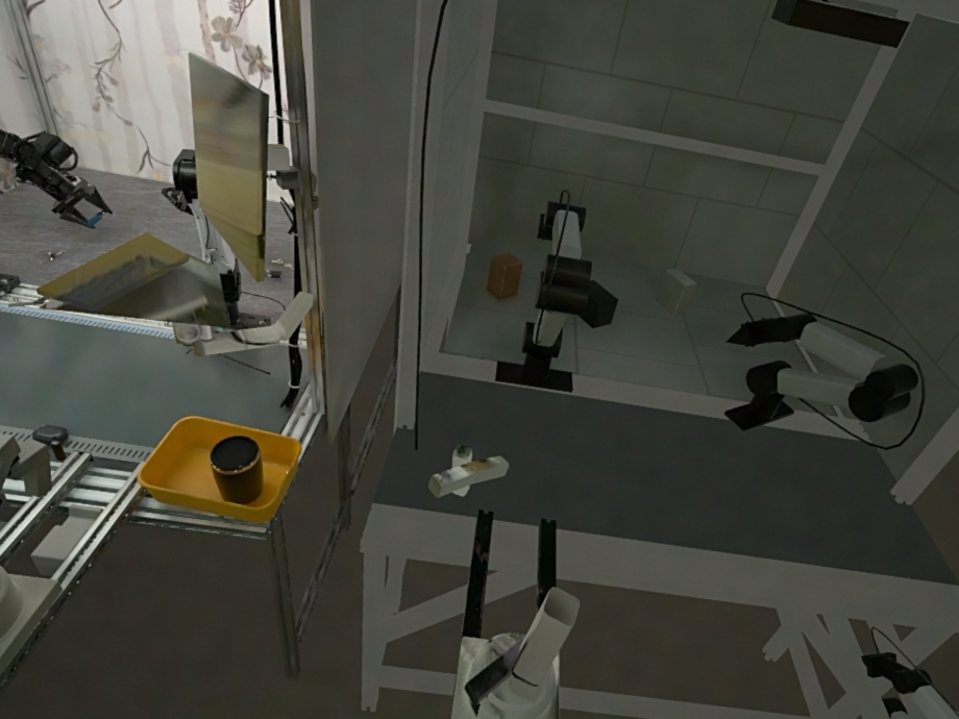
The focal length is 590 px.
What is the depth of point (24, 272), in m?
1.507
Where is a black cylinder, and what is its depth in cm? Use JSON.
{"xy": [237, 486], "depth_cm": 101.7}
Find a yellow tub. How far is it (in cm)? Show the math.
Location: (188, 438)
Edges: (151, 453), (290, 484)
Apparent span = sqrt((290 - 151)^2 + (484 - 453)^2) = 142 px
Actual span ≈ 24.6 cm
Distance = focal length * actual span / apparent span = 590 * 24.6 / 142 = 102.2 cm
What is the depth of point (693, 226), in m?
2.098
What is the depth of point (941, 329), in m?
1.377
